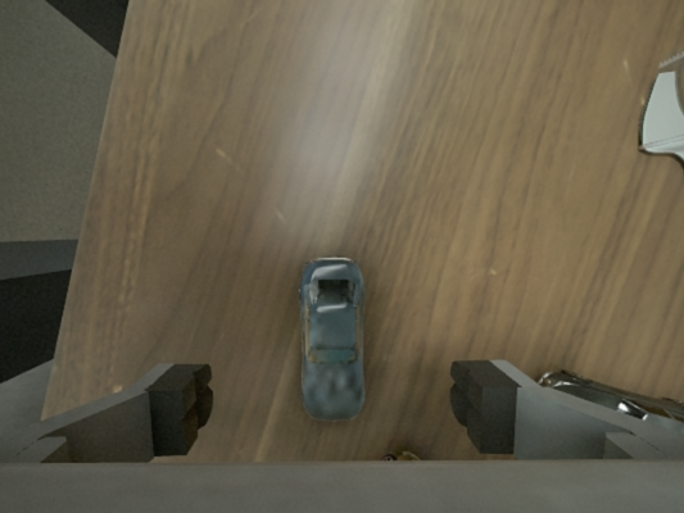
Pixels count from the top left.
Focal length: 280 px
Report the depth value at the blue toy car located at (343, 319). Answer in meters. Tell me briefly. 0.110m, roughly.
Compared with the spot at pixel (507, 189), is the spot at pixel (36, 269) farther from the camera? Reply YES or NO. YES
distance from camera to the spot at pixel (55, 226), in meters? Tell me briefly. Around 0.938m.
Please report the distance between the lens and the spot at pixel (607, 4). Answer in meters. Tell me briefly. Approximately 0.125m.
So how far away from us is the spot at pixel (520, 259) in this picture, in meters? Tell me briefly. Roughly 0.133m from the viewpoint.
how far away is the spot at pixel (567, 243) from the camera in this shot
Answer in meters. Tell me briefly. About 0.133m.
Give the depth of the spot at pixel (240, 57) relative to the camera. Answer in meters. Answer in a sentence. Its depth is about 0.118m.
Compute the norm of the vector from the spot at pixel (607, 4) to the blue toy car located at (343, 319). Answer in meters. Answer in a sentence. My estimate is 0.170m.
